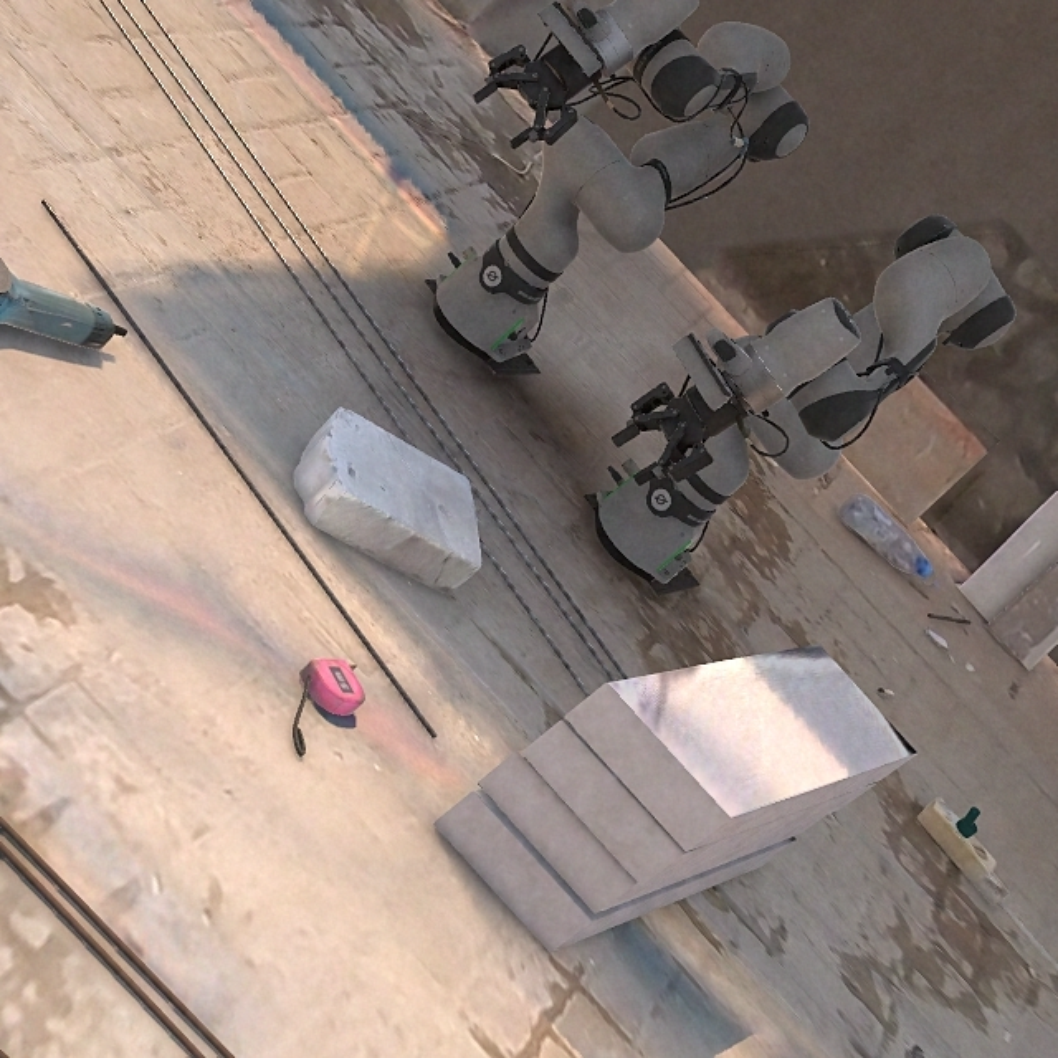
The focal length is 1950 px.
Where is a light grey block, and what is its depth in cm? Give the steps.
Position in the image: (404, 531)
Edge pixels: (303, 451), (480, 553)
Apparent size = sqrt((480 - 303)^2 + (553 - 451)^2) = 204 px
Real size: about 28.4 cm
Distance from the camera = focal length * real size / apparent size = 1950 * 28.4 / 204 = 271.5 cm
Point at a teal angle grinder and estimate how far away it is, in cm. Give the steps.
Position in the image: (15, 296)
Edge pixels: (43, 335), (64, 294)
Apparent size = sqrt((64 - 43)^2 + (335 - 294)^2) = 46 px
Real size: about 5.7 cm
Distance from the camera = focal length * real size / apparent size = 1950 * 5.7 / 46 = 241.6 cm
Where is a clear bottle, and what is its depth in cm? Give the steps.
Position in the image: (853, 506)
Edge pixels: (846, 497), (932, 583)
Apparent size = sqrt((932 - 846)^2 + (583 - 497)^2) = 122 px
Real size: about 26.8 cm
Distance from the camera = focal length * real size / apparent size = 1950 * 26.8 / 122 = 428.4 cm
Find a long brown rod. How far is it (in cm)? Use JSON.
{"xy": [197, 1055], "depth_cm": 180.8}
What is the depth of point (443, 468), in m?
2.783
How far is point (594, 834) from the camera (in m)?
2.257
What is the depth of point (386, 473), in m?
2.649
